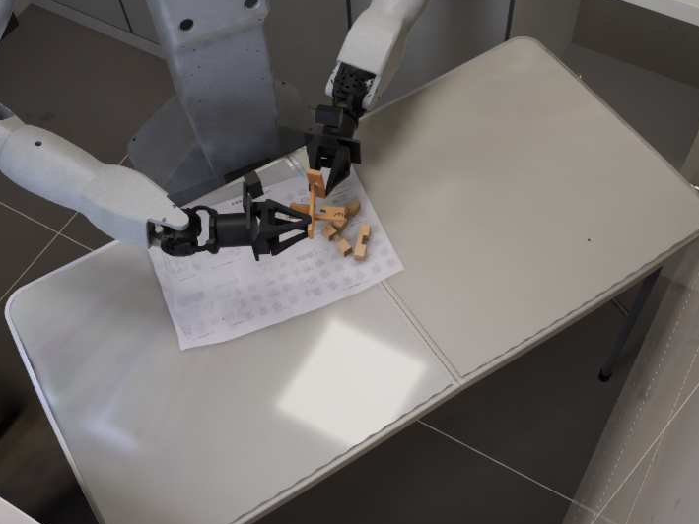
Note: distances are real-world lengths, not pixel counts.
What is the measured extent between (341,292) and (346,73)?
0.40m

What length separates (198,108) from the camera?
1.72m

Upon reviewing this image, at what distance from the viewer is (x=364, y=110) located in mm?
1583

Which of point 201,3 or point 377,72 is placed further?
point 377,72

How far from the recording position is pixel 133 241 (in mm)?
1431

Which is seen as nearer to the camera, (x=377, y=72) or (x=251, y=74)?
(x=377, y=72)

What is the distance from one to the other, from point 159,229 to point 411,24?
618mm

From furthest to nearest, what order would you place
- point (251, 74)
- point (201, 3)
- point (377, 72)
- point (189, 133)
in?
point (189, 133)
point (251, 74)
point (377, 72)
point (201, 3)

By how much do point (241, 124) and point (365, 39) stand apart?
382 mm

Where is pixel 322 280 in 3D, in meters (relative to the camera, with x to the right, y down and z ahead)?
(-0.049, 0.033, 1.559)

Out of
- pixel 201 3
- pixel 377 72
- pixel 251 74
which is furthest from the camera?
pixel 251 74

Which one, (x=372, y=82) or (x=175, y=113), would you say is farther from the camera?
(x=175, y=113)

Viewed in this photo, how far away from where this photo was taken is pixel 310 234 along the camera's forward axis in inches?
55.37

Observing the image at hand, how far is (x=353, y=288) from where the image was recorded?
1.55m

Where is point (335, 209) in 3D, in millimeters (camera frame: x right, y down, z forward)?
(-23, -89, 1430)

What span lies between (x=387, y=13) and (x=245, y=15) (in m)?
0.26

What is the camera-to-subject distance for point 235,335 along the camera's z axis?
4.951 ft

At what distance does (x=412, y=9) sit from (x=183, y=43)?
424mm

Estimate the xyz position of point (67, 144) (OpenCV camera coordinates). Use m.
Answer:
(-0.470, -0.196, 1.425)

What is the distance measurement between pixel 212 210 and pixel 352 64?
1.265ft

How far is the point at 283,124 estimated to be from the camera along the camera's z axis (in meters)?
2.18

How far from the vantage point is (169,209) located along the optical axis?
1.39m

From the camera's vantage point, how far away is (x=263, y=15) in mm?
1530
